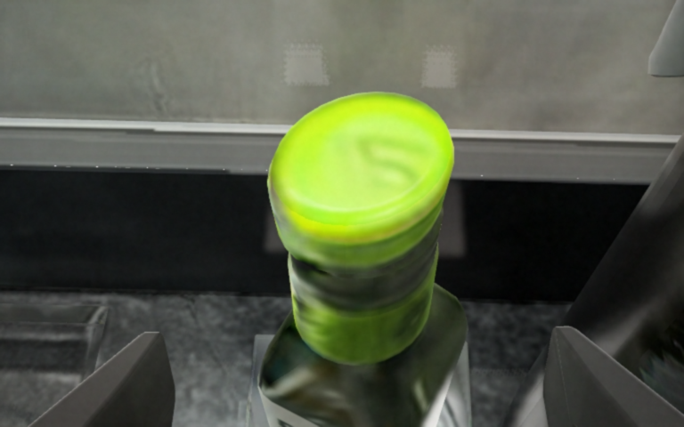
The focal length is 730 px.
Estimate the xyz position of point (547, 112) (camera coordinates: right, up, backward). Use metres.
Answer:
(0.075, 0.037, -0.264)

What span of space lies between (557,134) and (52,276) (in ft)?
0.779

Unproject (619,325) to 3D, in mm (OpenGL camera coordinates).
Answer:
(64, -26, -167)

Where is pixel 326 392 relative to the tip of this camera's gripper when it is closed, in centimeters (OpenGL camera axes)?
(-0.6, -1.9, -5.5)

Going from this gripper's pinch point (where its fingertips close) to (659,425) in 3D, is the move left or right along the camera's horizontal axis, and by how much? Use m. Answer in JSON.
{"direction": "right", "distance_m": 0.032}

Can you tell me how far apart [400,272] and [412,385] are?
48 mm

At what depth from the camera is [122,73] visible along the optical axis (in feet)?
0.842

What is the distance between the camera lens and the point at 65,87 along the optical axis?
0.868 feet

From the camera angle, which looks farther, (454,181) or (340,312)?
(454,181)

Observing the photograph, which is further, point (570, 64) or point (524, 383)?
point (524, 383)

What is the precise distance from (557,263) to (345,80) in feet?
0.425

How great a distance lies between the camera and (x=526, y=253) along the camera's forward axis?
30.7cm

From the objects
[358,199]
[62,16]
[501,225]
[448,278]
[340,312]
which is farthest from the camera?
[448,278]

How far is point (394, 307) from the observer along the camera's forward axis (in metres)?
0.140

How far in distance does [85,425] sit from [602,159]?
0.744 ft

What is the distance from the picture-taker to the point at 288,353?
172 millimetres

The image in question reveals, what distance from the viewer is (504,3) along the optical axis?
0.727 ft

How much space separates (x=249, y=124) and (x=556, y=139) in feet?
0.380

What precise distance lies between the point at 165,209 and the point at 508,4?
15.2 centimetres

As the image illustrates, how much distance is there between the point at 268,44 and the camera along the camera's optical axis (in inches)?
9.49

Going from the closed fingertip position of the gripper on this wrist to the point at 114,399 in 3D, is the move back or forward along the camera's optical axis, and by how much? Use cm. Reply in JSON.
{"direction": "back", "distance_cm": 2.4}

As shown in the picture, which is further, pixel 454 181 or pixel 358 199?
pixel 454 181

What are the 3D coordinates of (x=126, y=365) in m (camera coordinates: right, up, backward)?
(-0.029, -0.020, -0.097)

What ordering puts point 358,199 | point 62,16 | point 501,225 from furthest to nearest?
point 501,225 → point 62,16 → point 358,199

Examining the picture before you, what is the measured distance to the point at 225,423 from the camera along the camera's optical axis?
31.7 centimetres

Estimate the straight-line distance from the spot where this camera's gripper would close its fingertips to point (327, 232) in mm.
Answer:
20

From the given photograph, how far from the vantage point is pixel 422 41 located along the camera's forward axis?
237 mm
